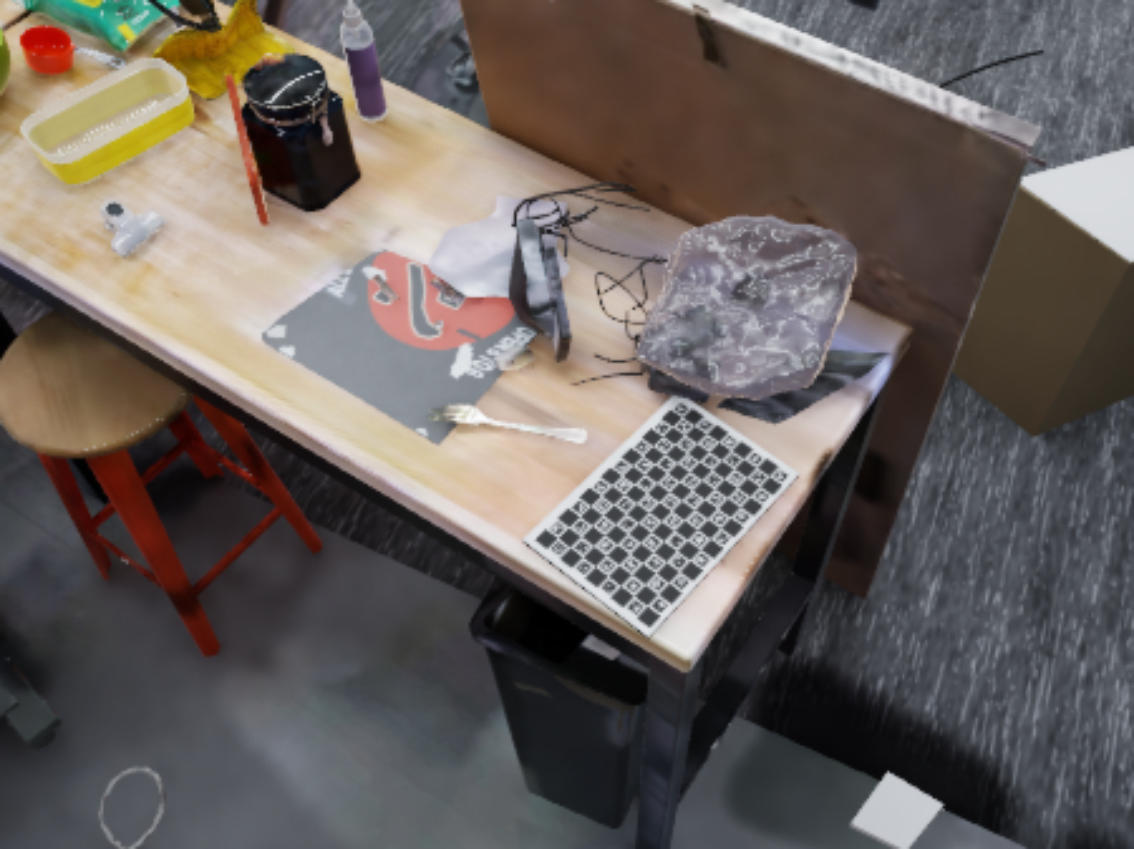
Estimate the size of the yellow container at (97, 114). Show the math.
True span ≈ 24.2 cm
Opposite edges: (40, 159), (185, 82)
Apparent span = √((185 - 40)² + (159 - 82)²) = 164 px
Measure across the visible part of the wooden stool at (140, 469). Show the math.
True span ≈ 57.0 cm
Opposite edges: (12, 341), (232, 561)
Apparent span = √((232 - 12)² + (561 - 341)²) = 311 px
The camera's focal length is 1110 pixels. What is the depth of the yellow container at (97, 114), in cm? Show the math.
Distance from the camera = focal length · true span / apparent span = 1110 · 24.2 / 164 = 163.8 cm
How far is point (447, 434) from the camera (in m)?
1.411
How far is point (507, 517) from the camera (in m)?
1.350
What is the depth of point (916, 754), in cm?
223.7
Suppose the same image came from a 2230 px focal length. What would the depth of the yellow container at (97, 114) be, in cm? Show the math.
Distance from the camera = focal length · true span / apparent span = 2230 · 24.2 / 164 = 329.1 cm
